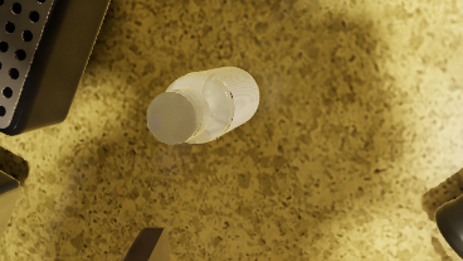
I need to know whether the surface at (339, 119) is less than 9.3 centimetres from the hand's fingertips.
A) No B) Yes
A
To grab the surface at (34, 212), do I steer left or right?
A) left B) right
A
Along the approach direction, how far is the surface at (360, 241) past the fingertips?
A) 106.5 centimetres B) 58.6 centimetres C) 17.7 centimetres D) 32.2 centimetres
C
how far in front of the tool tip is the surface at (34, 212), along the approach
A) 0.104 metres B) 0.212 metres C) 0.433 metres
B
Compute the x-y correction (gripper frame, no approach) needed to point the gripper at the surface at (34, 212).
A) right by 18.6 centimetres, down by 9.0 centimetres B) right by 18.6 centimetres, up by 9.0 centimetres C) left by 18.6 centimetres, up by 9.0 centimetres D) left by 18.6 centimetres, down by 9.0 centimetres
D
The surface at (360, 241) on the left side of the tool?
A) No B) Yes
A
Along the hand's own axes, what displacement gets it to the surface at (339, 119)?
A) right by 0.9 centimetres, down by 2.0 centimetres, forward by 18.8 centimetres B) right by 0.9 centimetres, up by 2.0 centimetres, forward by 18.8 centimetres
A
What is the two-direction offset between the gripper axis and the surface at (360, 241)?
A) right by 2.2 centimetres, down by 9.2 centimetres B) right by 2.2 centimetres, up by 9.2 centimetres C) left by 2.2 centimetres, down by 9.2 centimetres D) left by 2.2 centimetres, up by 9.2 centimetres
A
